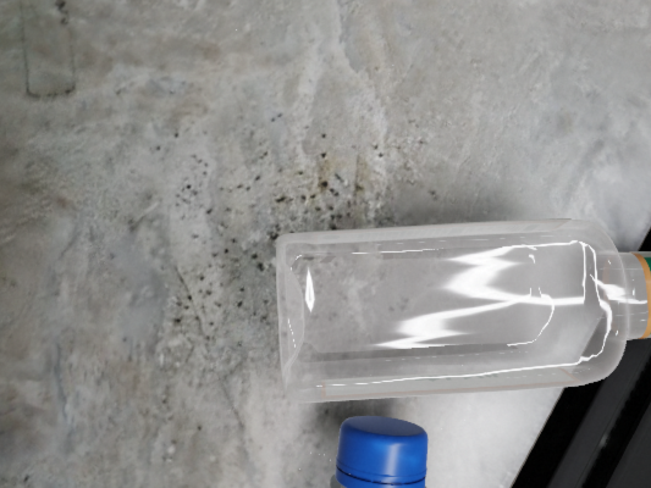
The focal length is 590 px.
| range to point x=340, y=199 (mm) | 231 |
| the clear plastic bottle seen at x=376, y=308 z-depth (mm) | 179 |
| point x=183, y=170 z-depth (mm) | 231 |
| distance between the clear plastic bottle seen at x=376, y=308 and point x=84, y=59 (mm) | 153 |
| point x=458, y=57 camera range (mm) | 234 |
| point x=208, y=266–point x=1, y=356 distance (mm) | 84 |
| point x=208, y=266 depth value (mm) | 229 |
